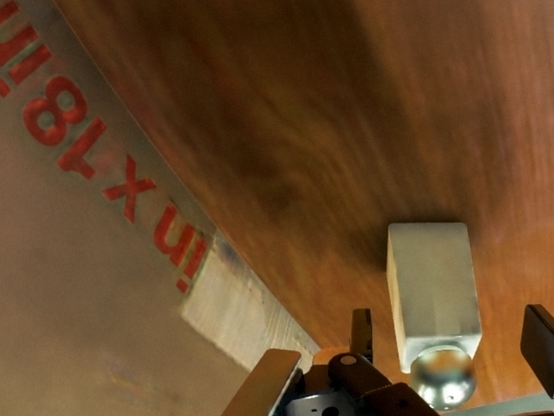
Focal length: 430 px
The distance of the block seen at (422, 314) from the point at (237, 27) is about 12 centimeters.
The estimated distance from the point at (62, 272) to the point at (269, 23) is 12 centimeters.
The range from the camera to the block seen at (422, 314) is 15 centimeters.
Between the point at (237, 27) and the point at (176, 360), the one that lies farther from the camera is the point at (176, 360).
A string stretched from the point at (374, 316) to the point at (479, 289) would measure 6 centimeters.
